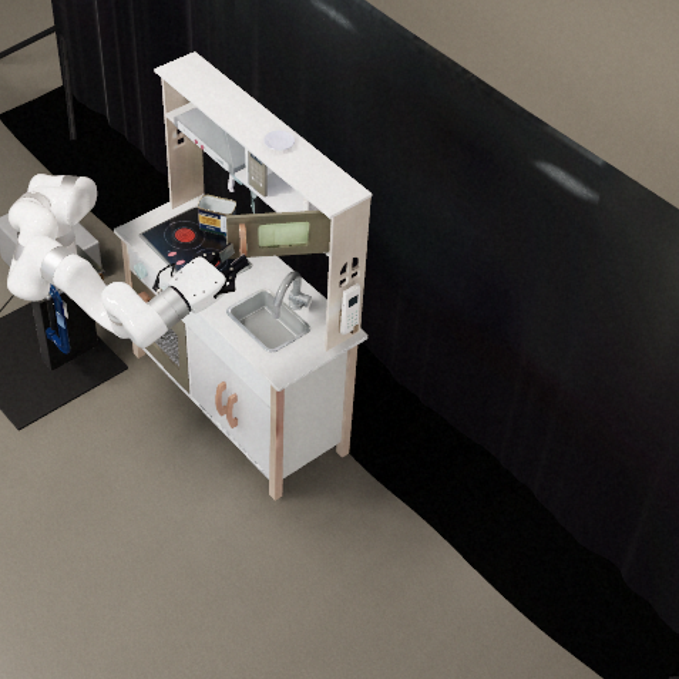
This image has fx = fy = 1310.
distance camera the faucet spout seen at 298,295
A) 5.17 meters B) 2.09 meters C) 3.29 meters
Answer:
C
distance camera the grey sink basin seen at 258,309
A) 0.95 meters B) 1.79 meters C) 3.37 meters
Answer:
C
distance camera pixel 296,395
A) 1.87 meters B) 3.27 meters C) 5.70 meters
Answer:
B
distance camera pixel 375,655
A) 18.43 meters B) 5.75 meters C) 10.29 meters D) 3.21 meters
Answer:
D
distance camera the white cabinet door seen at 246,414
A) 3.40 meters B) 12.16 meters C) 22.98 meters D) 6.43 meters
Answer:
A
distance camera the microwave door seen at 312,224
A) 0.40 meters B) 0.77 meters C) 2.92 meters D) 1.50 meters
Answer:
C
